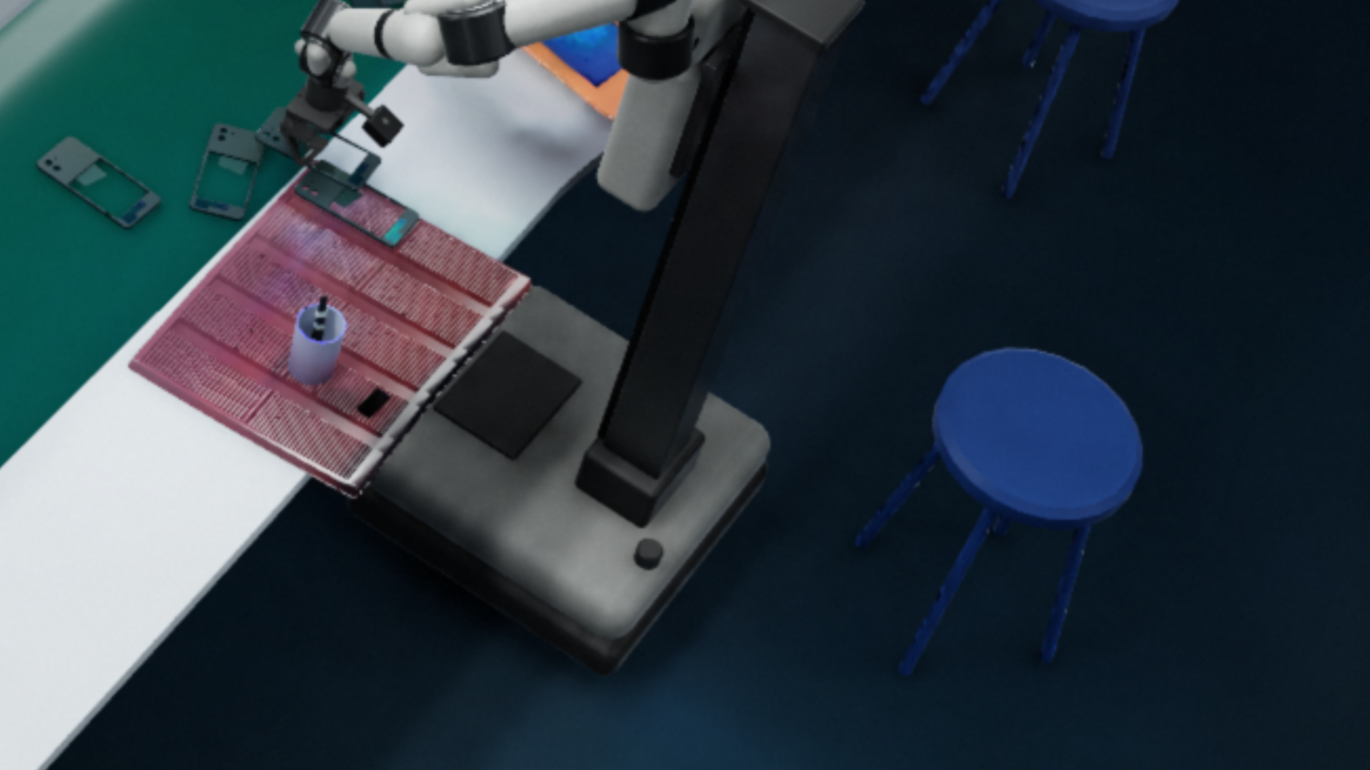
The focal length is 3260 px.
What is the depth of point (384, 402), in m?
4.167
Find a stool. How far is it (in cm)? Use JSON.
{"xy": [1059, 455], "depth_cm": 476.2}
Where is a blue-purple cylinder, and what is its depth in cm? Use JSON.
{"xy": [316, 362], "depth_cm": 413.0}
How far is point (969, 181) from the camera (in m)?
5.727
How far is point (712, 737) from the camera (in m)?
4.877
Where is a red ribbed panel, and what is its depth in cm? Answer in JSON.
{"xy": [266, 278], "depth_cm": 426.6}
